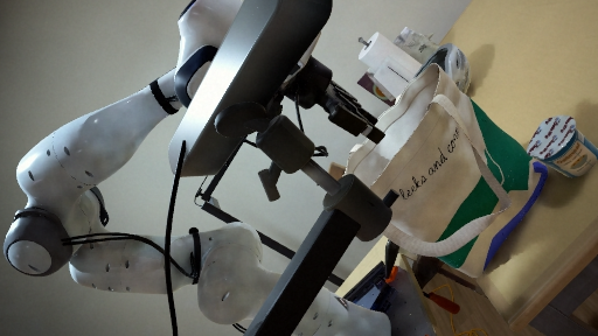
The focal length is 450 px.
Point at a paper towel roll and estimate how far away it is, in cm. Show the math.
Position in the image: (376, 60)
Edges: (376, 78), (399, 47)
Size in the image = √((399 − 376)² + (78 − 47)²) = 39 px
True size ≈ 13.7 cm
Distance from the camera = focal length × true size / size in the image = 450 × 13.7 / 39 = 158.1 cm
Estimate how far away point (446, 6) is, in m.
1.910
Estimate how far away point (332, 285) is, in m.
2.383
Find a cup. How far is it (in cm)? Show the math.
Position in the image: (578, 156)
Edges: (553, 168), (576, 128)
Size in the image = √((576 − 553)² + (168 − 128)²) = 46 px
True size ≈ 8.5 cm
Distance from the camera = focal length × true size / size in the image = 450 × 8.5 / 46 = 83.2 cm
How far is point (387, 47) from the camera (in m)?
1.637
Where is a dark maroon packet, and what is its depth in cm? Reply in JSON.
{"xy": [370, 85], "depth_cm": 191.0}
